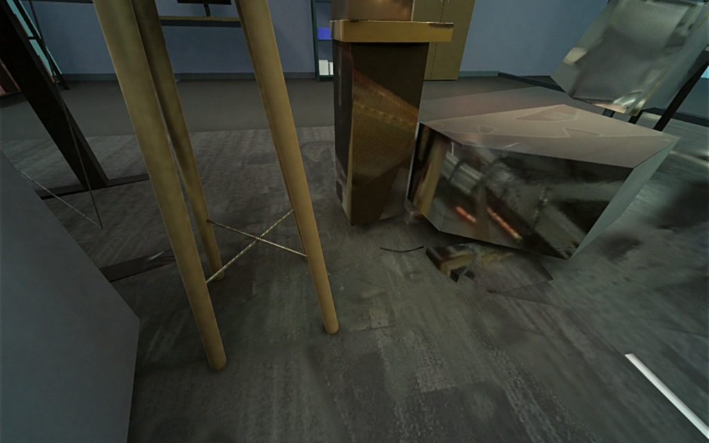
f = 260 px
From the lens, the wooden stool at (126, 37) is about 11.8 inches away.
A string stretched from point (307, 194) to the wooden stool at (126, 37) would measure 11.7 inches.
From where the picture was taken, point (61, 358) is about 12.4 inches away.
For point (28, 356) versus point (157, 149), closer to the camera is point (28, 356).
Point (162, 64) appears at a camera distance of 17.6 inches.
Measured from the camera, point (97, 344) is 15.3 inches away.
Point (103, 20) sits 11.4 inches from the camera.
